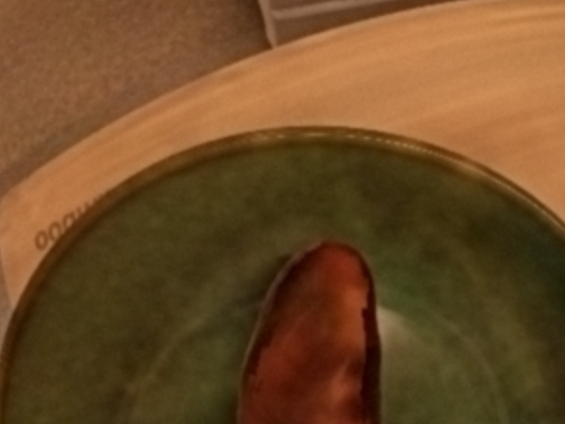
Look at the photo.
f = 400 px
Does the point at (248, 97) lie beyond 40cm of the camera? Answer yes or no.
No.
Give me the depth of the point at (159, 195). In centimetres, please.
The point at (159, 195) sits about 9.9cm away.
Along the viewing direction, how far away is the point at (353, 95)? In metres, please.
I'd estimate 0.157m.
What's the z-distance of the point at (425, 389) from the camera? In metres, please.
About 0.121m from the camera.
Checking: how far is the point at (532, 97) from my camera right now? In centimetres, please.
I'd say 14.8cm.
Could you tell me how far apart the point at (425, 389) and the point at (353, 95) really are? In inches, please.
~4.5in
